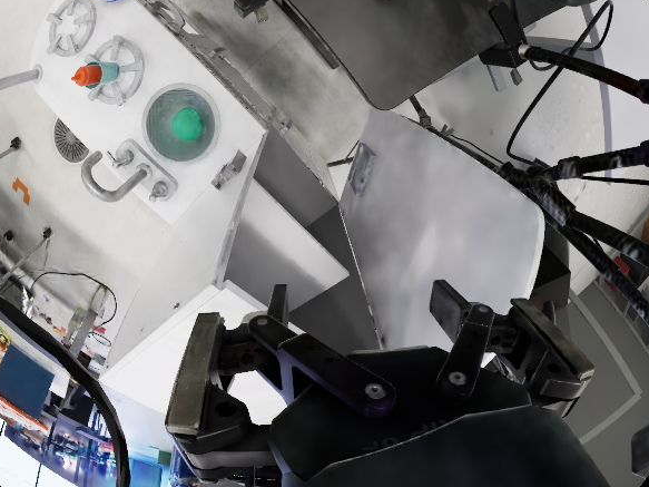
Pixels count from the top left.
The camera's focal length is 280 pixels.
### What left/right and up/down correction puts the point at (213,87) dead ahead of the jaws?
(a) 20.2 centimetres to the right / 21.7 centimetres up
(b) 20.2 centimetres to the left / 21.7 centimetres down
(c) 20.2 centimetres to the left / 21.7 centimetres up
(d) 20.2 centimetres to the right / 21.7 centimetres down
(c) 20.2 centimetres to the left / 21.7 centimetres up

### What left/right and up/down correction puts the point at (620,179) dead ahead of the jaws?
(a) 29.1 centimetres to the right / 8.9 centimetres up
(b) 29.1 centimetres to the left / 8.9 centimetres up
(c) 29.1 centimetres to the left / 8.9 centimetres down
(d) 29.1 centimetres to the right / 8.9 centimetres down
(a) 29.1 centimetres to the right / 8.9 centimetres up

### What left/right and up/down correction puts the point at (357,25) dead ahead of the jaws?
(a) 1.2 centimetres to the right / 20.0 centimetres up
(b) 1.2 centimetres to the right / 20.0 centimetres down
(a) 1.2 centimetres to the right / 20.0 centimetres up

### Along the approach direction, how far is the point at (620,179) past the fingertips? Measure in centimetres.
1.1 centimetres

